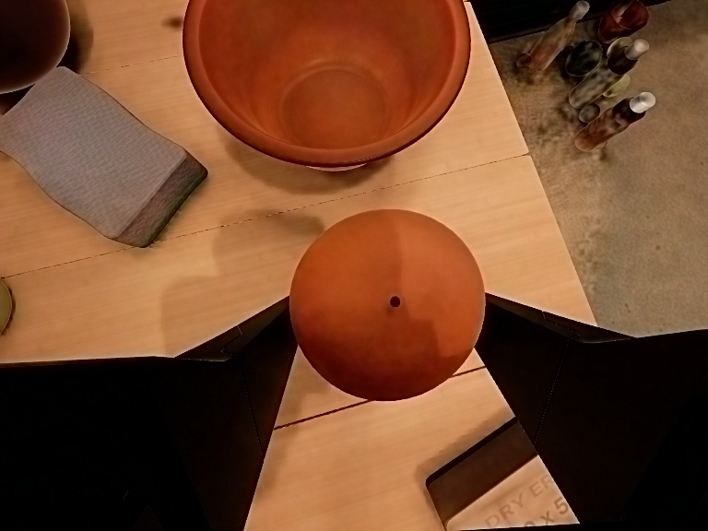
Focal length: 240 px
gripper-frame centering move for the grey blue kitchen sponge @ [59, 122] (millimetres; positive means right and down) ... [-199, -86]
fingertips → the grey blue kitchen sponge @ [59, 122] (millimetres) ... 234
